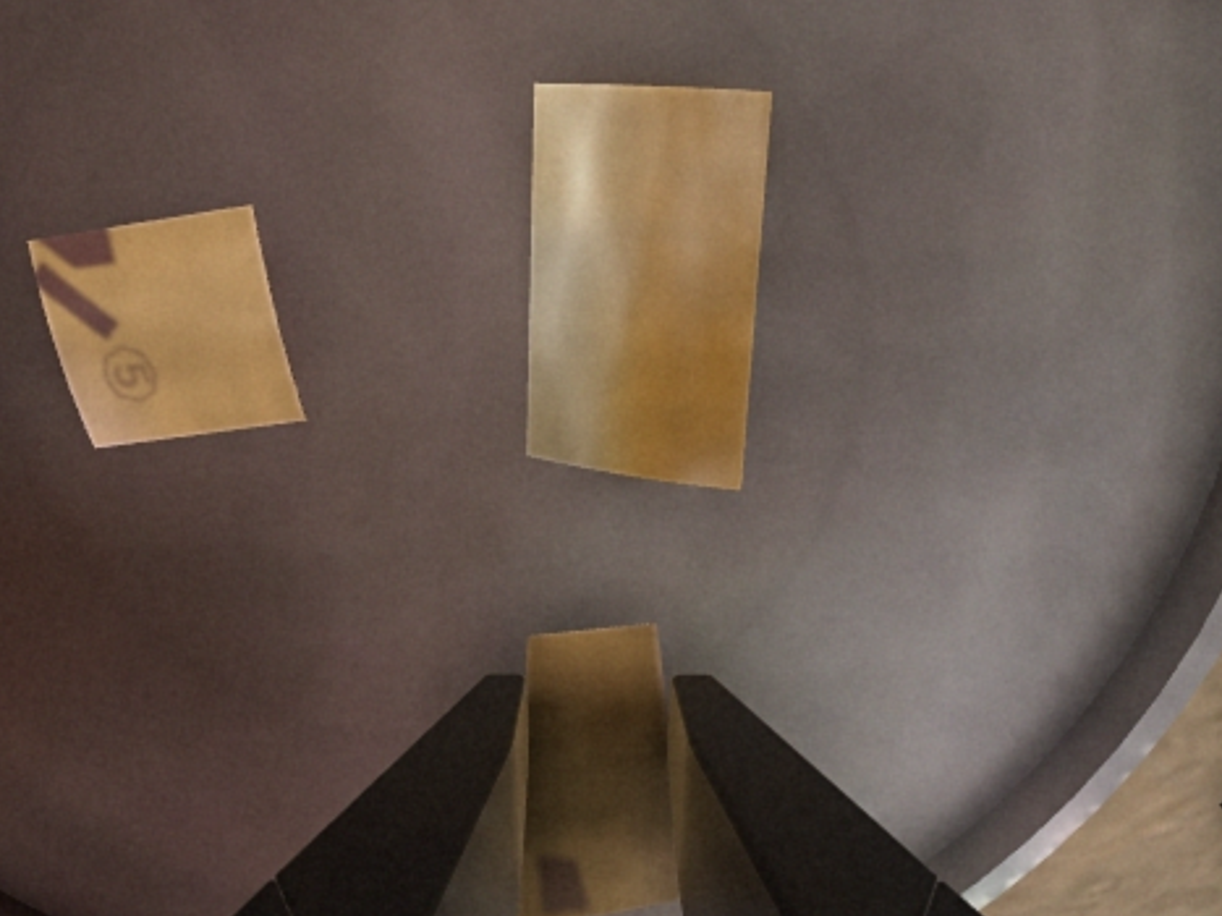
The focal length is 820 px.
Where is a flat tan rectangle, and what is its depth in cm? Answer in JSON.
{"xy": [616, 268], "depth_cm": 10.0}
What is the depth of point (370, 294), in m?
0.102
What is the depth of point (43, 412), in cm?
10.7
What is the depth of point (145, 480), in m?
0.110
